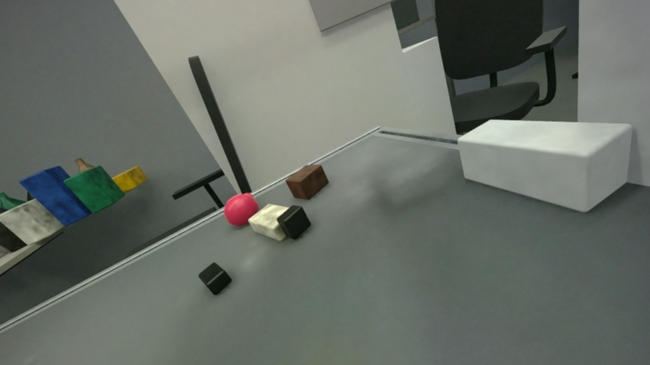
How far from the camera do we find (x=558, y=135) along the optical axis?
0.587ft

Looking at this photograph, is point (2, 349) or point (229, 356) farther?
point (2, 349)

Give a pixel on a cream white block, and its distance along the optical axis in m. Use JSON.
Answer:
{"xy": [270, 214], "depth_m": 0.321}

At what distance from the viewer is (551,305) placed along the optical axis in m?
0.13

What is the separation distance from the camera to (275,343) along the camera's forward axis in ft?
0.59

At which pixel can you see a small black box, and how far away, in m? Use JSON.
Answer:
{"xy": [296, 217], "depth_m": 0.283}

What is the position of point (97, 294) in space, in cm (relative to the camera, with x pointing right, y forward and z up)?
(-35.1, 37.6, -17.3)

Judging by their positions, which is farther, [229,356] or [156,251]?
[156,251]

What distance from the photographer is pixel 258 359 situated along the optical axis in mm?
173

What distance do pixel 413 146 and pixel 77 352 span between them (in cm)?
48.9

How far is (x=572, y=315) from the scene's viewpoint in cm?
12.5

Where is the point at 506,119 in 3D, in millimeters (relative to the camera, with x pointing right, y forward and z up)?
(756, 1018, 264)

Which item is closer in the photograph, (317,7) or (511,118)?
(317,7)

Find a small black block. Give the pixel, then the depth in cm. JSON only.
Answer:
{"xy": [220, 279], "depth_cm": 25.6}

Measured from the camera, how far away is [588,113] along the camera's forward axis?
0.586 feet

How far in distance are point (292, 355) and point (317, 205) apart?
195 millimetres

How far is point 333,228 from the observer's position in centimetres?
27.7

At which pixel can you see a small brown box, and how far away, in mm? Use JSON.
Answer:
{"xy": [310, 183], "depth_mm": 365}

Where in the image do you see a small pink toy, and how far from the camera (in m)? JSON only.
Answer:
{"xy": [240, 203], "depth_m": 0.369}

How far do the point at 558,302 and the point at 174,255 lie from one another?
451 mm

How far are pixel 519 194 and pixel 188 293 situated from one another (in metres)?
0.35

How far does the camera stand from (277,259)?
26.8cm
